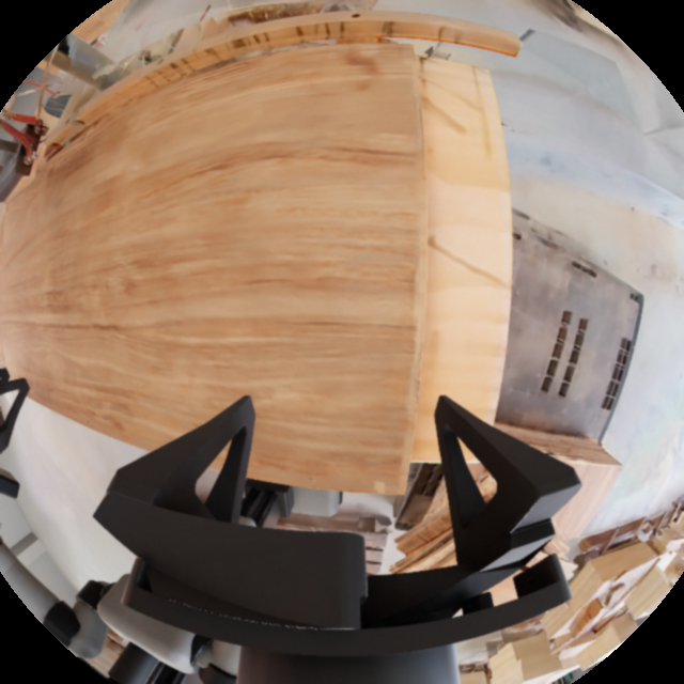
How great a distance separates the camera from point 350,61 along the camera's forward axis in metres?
0.13

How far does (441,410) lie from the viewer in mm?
123

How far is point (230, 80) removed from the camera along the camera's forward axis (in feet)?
0.46

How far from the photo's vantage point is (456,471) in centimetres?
10.7

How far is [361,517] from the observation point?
111.4 cm

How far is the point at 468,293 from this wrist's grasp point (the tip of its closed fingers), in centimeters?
10.4

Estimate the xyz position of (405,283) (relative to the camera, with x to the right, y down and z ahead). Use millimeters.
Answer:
(36, -33, 155)

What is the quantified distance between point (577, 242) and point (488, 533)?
126.9 centimetres

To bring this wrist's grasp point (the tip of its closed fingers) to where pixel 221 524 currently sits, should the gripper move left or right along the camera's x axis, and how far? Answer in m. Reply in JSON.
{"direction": "left", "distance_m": 0.028}

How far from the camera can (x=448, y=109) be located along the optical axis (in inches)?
5.63

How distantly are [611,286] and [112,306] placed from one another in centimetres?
132.8

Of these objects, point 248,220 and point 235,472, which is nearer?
point 235,472

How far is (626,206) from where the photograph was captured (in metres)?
0.74

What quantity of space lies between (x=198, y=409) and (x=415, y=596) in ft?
0.59

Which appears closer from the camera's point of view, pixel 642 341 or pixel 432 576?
pixel 432 576

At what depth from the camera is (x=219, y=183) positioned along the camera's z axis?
156mm

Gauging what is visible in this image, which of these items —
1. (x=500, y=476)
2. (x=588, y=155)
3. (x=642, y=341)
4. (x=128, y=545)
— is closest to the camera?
(x=128, y=545)

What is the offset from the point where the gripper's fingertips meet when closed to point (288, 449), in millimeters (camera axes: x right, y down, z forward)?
(-38, 42, 49)

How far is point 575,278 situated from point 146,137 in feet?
3.71

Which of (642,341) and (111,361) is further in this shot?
(642,341)

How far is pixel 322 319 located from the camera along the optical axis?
6.44 inches

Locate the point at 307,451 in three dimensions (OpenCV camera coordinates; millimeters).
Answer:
(-23, 73, 179)

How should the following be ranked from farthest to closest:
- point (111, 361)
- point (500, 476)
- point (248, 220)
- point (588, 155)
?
point (588, 155)
point (111, 361)
point (248, 220)
point (500, 476)

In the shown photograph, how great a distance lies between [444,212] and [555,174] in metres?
1.19

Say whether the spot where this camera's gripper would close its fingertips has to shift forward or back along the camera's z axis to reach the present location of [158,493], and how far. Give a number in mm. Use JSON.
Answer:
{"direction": "back", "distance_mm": 77}

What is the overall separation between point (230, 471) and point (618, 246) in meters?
1.53

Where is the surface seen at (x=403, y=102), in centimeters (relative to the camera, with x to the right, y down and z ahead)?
(4.0, -15.5, 13.4)
